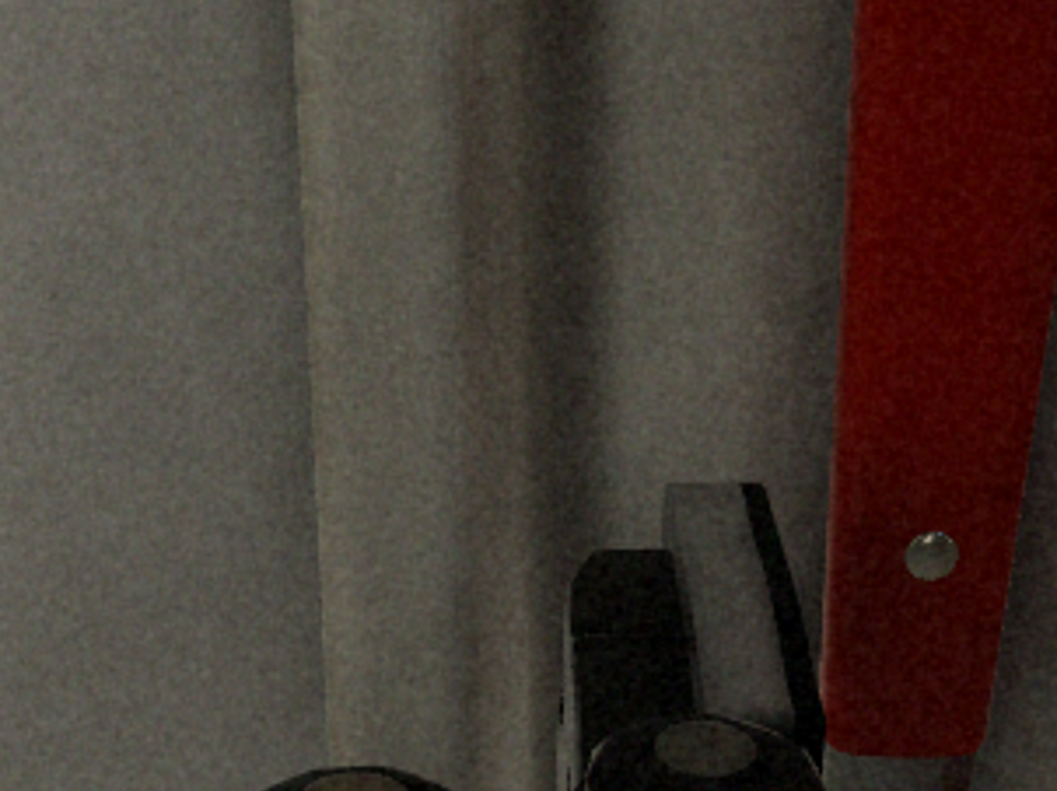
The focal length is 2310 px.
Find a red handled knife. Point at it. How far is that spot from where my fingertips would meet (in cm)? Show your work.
Where the fingertips would meet: at (939, 615), depth ≈ 16.6 cm
Red handled knife: at (922, 509), depth ≈ 19.4 cm
Forward = object depth - fingertip depth = 19.4 - 16.6 = 2.8 cm
Right of the fingertips ≈ 0.5 cm
Down from the fingertips ≈ -0.6 cm
Total distance = √(forward² + right² + down²) = √(2.8² + 0.5² + (-0.6)²) = 2.9 cm
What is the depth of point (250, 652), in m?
0.218
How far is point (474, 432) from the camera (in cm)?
17.9
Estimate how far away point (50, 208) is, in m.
0.203
